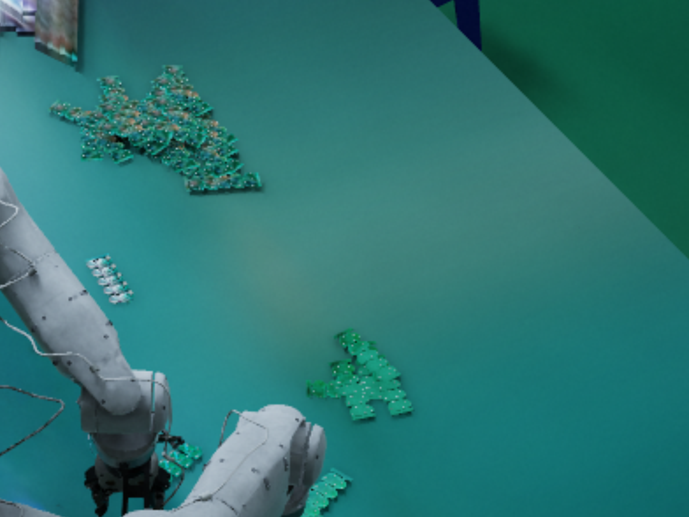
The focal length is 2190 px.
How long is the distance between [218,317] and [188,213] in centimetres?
23.5

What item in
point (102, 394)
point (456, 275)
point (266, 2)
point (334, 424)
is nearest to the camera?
point (102, 394)

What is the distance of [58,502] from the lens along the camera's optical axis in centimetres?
294.5

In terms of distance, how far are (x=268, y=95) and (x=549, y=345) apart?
706 mm

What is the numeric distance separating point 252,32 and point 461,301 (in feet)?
2.391

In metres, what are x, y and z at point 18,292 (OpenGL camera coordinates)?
(-0.389, -0.041, -2.632)

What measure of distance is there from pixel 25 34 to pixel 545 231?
95.4 centimetres

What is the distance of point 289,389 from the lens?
312.9 cm

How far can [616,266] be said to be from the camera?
3372mm

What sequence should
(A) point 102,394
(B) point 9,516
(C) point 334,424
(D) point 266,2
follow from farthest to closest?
1. (D) point 266,2
2. (C) point 334,424
3. (A) point 102,394
4. (B) point 9,516

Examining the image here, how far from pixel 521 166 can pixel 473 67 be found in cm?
26.5

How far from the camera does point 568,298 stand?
10.865ft

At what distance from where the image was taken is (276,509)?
2.470 meters

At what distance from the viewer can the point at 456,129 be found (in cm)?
359.6

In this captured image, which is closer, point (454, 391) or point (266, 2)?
point (454, 391)

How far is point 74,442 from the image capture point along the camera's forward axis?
302.6cm

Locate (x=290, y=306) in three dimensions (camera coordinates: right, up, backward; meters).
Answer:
(-0.079, -0.072, -3.255)

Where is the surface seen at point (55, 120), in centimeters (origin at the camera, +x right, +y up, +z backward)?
(-46.5, 22.2, -354.0)

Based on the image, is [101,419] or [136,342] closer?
[101,419]

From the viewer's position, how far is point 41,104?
3567 millimetres

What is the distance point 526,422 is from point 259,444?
0.735 meters

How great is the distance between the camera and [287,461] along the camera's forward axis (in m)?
2.473

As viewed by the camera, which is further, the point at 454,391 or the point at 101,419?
the point at 454,391
